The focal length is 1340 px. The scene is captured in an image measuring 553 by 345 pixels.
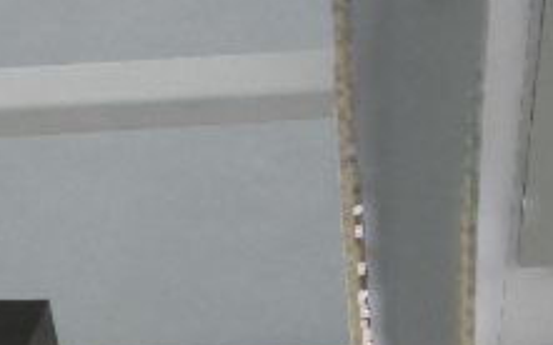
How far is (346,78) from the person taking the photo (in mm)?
179

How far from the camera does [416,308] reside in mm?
212

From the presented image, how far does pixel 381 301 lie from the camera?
0.21 meters

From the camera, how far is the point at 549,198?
0.916 ft

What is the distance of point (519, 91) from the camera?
261 millimetres
